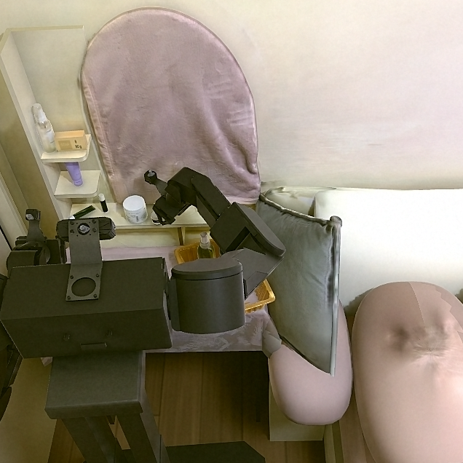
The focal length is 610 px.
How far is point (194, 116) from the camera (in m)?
1.546
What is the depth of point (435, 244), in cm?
171.5
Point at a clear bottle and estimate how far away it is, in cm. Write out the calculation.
Location: (44, 133)
Endpoints: (35, 103), (52, 152)
Size in pixels = sqrt((52 - 35)**2 + (152 - 103)**2) = 52 px
Actual size ~ 13.5 cm
Distance = focal length * actual size / size in pixels = 610 * 13.5 / 52 = 158.4 cm
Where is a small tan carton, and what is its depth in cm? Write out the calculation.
Location: (72, 143)
Endpoints: (54, 142), (86, 139)
Size in pixels = sqrt((86 - 54)**2 + (142 - 139)**2) = 32 px
Actual size ~ 8.0 cm
Distance = focal length * actual size / size in pixels = 610 * 8.0 / 32 = 152.5 cm
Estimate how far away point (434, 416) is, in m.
1.442
